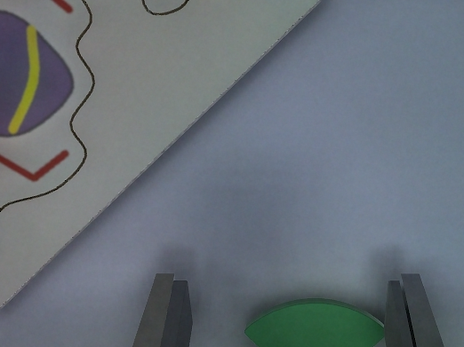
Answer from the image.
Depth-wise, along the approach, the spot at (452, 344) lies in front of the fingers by 0.5 centimeters.
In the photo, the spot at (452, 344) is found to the right of the gripper.
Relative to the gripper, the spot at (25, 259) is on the left.
